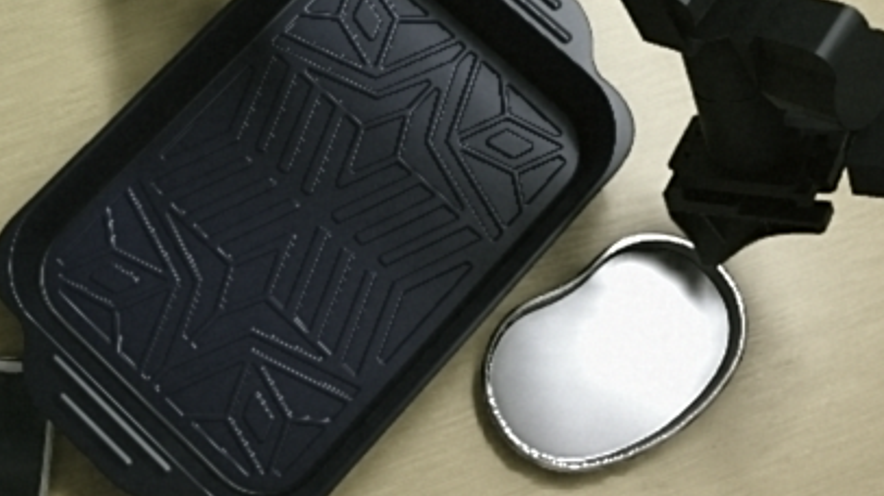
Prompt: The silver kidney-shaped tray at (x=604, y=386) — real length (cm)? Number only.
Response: 19.6

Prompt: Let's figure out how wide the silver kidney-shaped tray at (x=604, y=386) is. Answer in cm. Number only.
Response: 12.5

